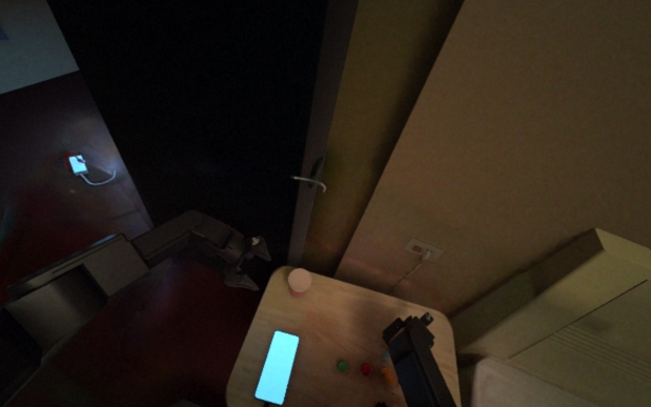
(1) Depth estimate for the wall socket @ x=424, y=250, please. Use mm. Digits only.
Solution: 941
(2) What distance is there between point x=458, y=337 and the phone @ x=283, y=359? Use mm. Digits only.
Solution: 729
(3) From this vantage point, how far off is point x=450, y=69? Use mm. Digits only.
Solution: 562
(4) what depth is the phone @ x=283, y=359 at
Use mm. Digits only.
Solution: 690
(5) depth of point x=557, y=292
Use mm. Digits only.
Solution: 716
